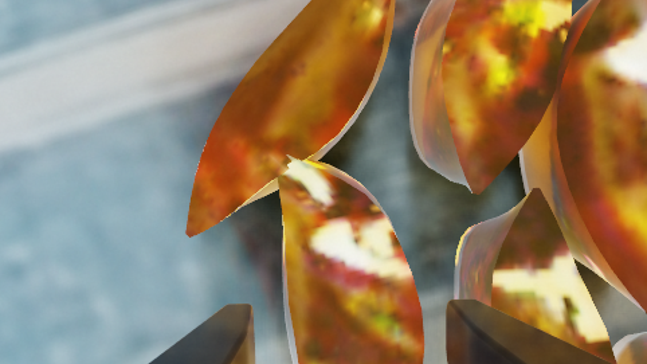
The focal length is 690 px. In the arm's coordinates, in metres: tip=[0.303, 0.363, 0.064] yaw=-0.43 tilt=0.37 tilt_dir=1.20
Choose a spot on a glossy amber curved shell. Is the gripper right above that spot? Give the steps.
Glossy amber curved shell: at (359, 258)
Where the gripper would land: (346, 330)
Gap right in the picture ≈ 0.003 m
Gap up in the picture ≈ 0.012 m
Picture right, in the arm's axes = (cos(yaw), sin(yaw)) = (cos(-0.43), sin(-0.43)) = (0.909, -0.417)
Picture up, in the arm's axes = (-sin(yaw), cos(yaw)) = (0.417, 0.909)
Move = gap right × picture right + gap up × picture up = 0.003 × (0.909, -0.417) + 0.012 × (0.417, 0.909) = (0.008, 0.010) m
Target = tip + move = (0.303, 0.363) + (0.008, 0.010) = (0.311, 0.373) m
Distance to move = √(0.008² + 0.010²) = 0.013 m
Lined up (within 0.02 m)? 0.013 < 0.02, so yes
